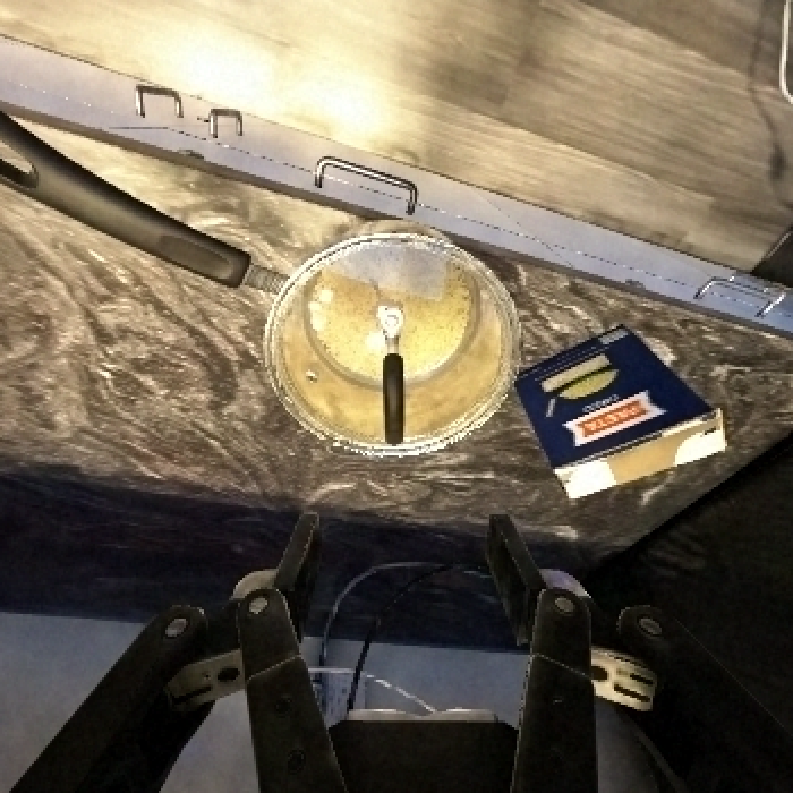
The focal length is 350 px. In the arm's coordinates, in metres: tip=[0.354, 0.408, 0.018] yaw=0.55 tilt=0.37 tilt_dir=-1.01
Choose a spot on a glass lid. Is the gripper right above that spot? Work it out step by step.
Glass lid: pixel (356, 329)
Spot straight below the gripper: (398, 414)
Gap right in the picture: about -0.025 m
Gap up in the picture: about 0.030 m
Picture right, in the arm's axes = (cos(yaw), sin(yaw)) = (cos(0.55), sin(0.55)) = (0.853, 0.523)
Picture up, in the arm's axes = (-sin(yaw), cos(yaw)) = (-0.523, 0.853)
Move = gap right * picture right + gap up * picture up = -0.025 * (0.853, 0.523) + 0.030 * (-0.523, 0.853) = (-0.037, 0.013) m
New position = tip + move = (0.354, 0.408) + (-0.037, 0.013) = (0.317, 0.421) m
Length of the move = sqrt((-0.037)^2 + 0.013^2) = 0.039 m
Lined up (within 0.02 m)? 0.039 >= 0.02, so no
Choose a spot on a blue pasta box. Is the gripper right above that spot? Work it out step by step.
Blue pasta box: pixel (567, 399)
Spot straight below the gripper: (398, 414)
Gap right in the picture: about 0.152 m
Gap up in the picture: about -0.060 m (measured in the arm's xy plane; from this camera angle, the point appears above the landing spot)
Picture right, in the arm's axes = (cos(yaw), sin(yaw)) = (cos(0.55), sin(0.55)) = (0.853, 0.523)
Picture up, in the arm's axes = (-sin(yaw), cos(yaw)) = (-0.523, 0.853)
Move = gap right * picture right + gap up * picture up = 0.152 * (0.853, 0.523) + (-0.060) * (-0.523, 0.853) = (0.161, 0.028) m
New position = tip + move = (0.354, 0.408) + (0.161, 0.028) = (0.515, 0.436) m
Length of the move = sqrt(0.161^2 + 0.028^2) = 0.163 m
Lined up (within 0.02 m)? 0.163 >= 0.02, so no
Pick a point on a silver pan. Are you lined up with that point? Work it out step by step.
Silver pan: pixel (41, 182)
Spot straight below the gripper: (398, 414)
Gap right in the picture: about -0.156 m
Gap up in the picture: about 0.106 m
Picture right, in the arm's axes = (cos(yaw), sin(yaw)) = (cos(0.55), sin(0.55)) = (0.853, 0.523)
Picture up, in the arm's axes = (-sin(yaw), cos(yaw)) = (-0.523, 0.853)
Move = gap right * picture right + gap up * picture up = -0.156 * (0.853, 0.523) + 0.106 * (-0.523, 0.853) = (-0.189, 0.009) m
New position = tip + move = (0.354, 0.408) + (-0.189, 0.009) = (0.165, 0.417) m
Length of the move = sqrt((-0.189)^2 + 0.009^2) = 0.189 m
Lined up (within 0.02 m)? 0.189 >= 0.02, so no
